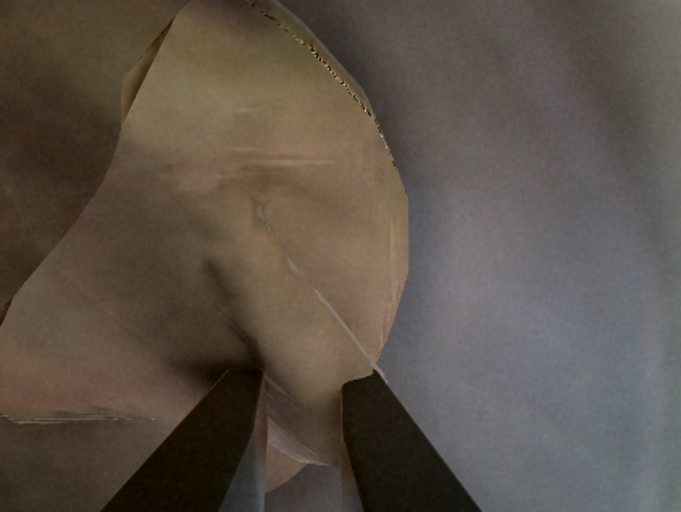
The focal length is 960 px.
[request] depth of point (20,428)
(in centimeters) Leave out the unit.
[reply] 14.8
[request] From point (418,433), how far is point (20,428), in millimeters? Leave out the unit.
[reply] 78
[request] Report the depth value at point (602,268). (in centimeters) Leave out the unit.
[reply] 11.6
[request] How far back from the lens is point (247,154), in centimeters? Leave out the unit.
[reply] 11.3
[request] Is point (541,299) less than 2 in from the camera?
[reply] No.
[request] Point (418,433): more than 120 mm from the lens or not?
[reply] No.
